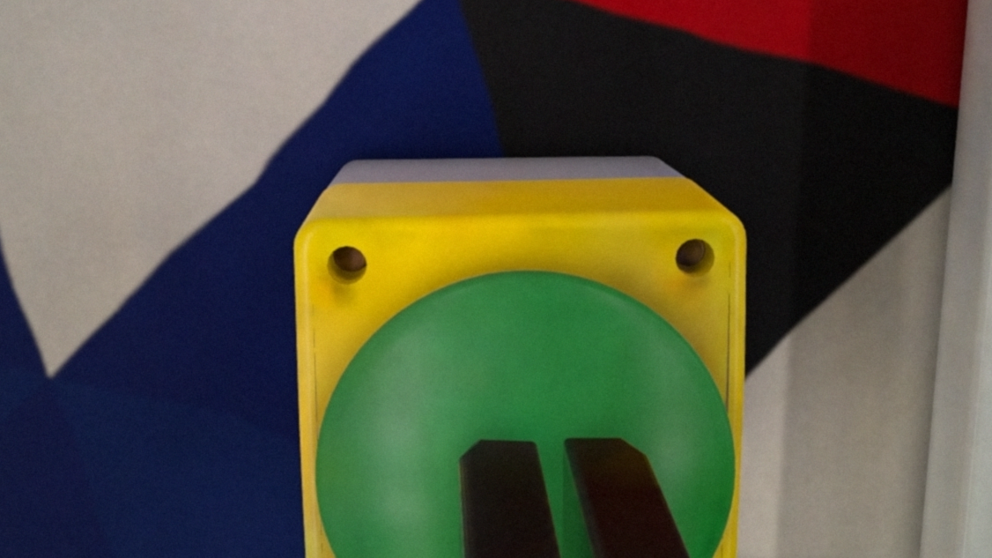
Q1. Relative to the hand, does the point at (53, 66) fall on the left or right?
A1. Left.

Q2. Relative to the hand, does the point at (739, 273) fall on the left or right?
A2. Right.

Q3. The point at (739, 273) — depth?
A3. 17.5 cm.

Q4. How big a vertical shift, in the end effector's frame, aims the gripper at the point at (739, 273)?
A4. Up: 1.7 cm.

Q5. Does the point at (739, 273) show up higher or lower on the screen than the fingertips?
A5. Higher.

